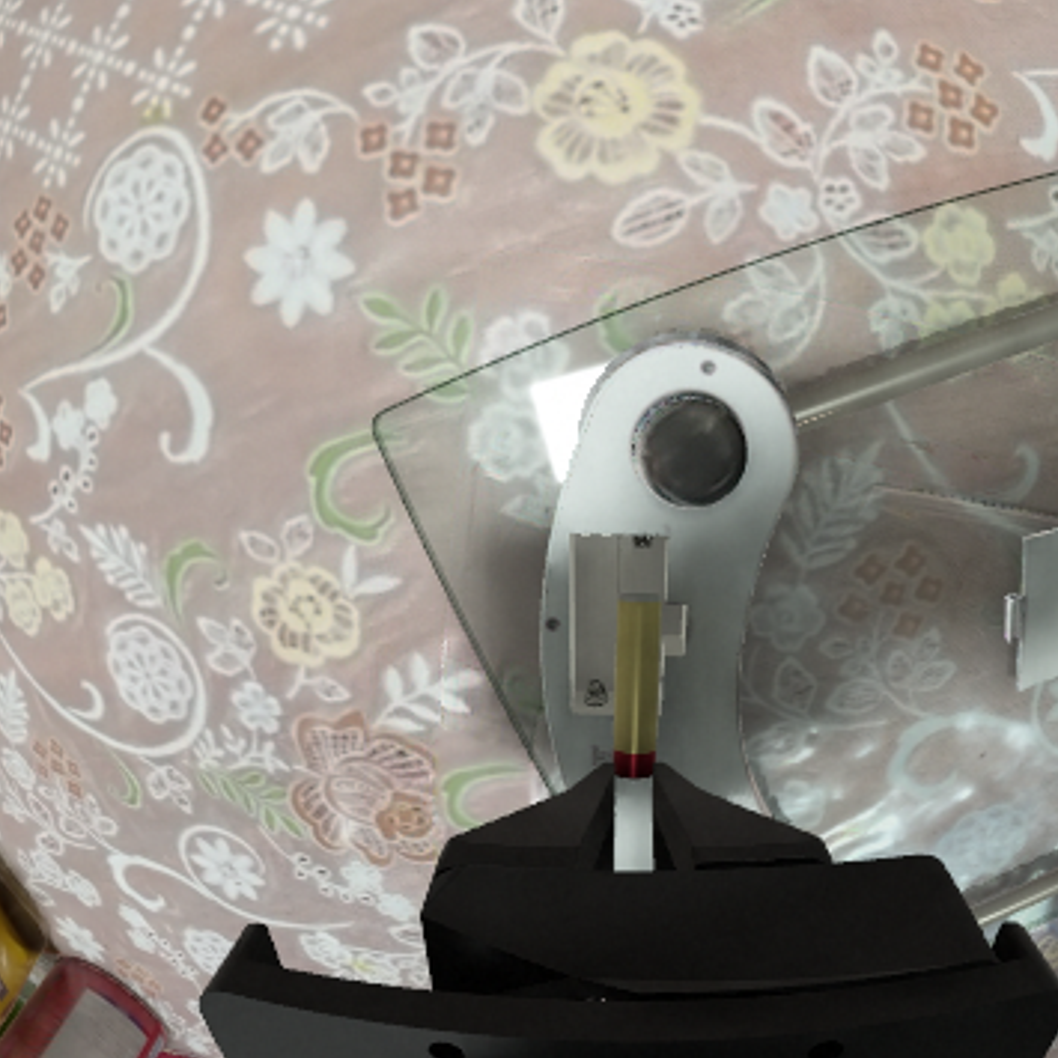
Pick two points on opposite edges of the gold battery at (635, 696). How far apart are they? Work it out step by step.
Real size ~ 4.3 cm
Opposite edges: (633, 780), (639, 593)
Apparent size = sqrt((639 - 633)**2 + (780 - 593)**2) = 187 px
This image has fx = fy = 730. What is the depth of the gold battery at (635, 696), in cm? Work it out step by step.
Depth = focal length * real size / apparent size = 730 * 4.3 / 187 = 16.8 cm
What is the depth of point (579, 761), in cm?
18.8
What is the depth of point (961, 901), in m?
0.08
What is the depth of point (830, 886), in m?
0.08
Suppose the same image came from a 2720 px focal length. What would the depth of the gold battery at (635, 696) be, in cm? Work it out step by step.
Depth = focal length * real size / apparent size = 2720 * 4.3 / 187 = 62.5 cm
